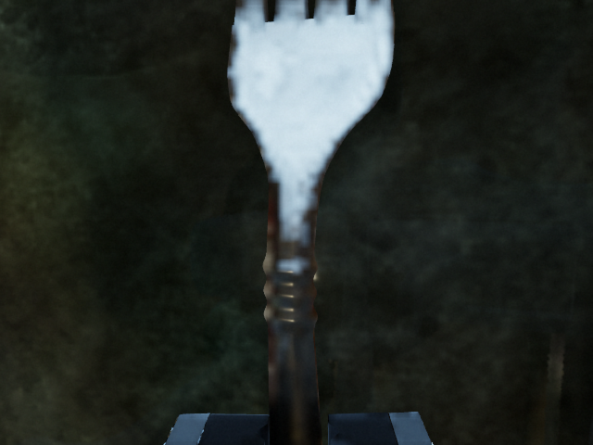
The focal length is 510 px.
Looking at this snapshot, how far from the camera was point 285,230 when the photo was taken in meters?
0.071

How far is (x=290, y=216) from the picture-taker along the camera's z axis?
71 mm

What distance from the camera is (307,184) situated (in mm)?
72

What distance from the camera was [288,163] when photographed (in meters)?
0.073

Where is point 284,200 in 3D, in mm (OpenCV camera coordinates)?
(-2, -3, 72)

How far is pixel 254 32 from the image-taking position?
7.8 cm

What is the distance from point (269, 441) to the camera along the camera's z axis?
8.1 cm

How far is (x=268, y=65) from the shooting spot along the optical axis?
0.253 ft

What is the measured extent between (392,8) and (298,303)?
4.3 centimetres

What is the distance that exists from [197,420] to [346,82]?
0.056m

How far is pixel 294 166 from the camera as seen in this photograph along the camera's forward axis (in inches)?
2.85

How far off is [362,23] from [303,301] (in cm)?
4.0

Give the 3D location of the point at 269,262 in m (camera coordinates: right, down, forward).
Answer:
(-0.004, 0.006, 0.072)
